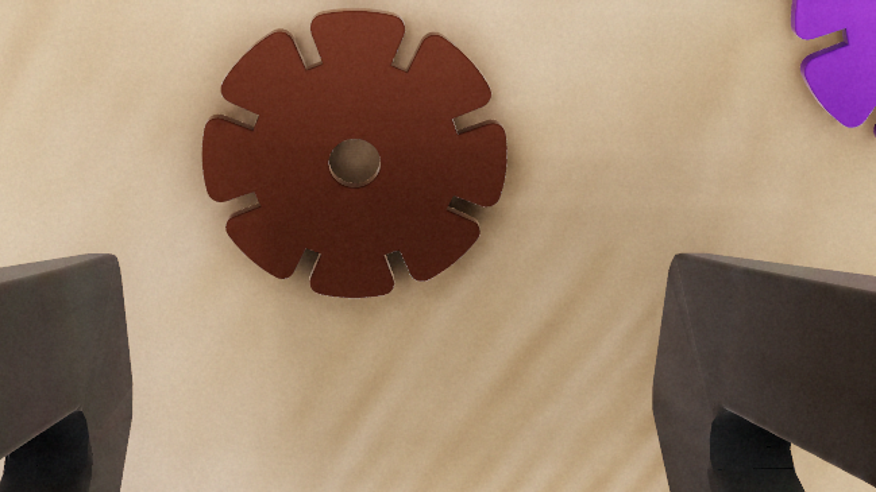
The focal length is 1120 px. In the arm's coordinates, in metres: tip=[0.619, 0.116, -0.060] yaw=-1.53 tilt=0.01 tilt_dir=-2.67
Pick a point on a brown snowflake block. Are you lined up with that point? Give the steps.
Brown snowflake block: at (429, 144)
Where the gripper would land: (382, 173)
Offset right in the image ≈ 0.005 m
Offset up in the image ≈ 0.003 m
Image right, in the arm's axes = (cos(yaw), sin(yaw)) = (cos(-1.53), sin(-1.53)) = (0.041, -0.999)
Image up, in the arm's axes = (-sin(yaw), cos(yaw)) = (0.999, 0.041)
Move = offset right * image right + offset up * image up = 0.005 * (0.041, -0.999) + 0.003 * (0.999, 0.041) = (0.003, -0.005) m
Target = tip + move = (0.619, 0.116) + (0.003, -0.005) = (0.622, 0.111) m
Distance to move = sqrt(0.003^2 + (-0.005)^2) = 0.006 m
Lined up (within 0.02 m)? 0.006 < 0.02, so yes
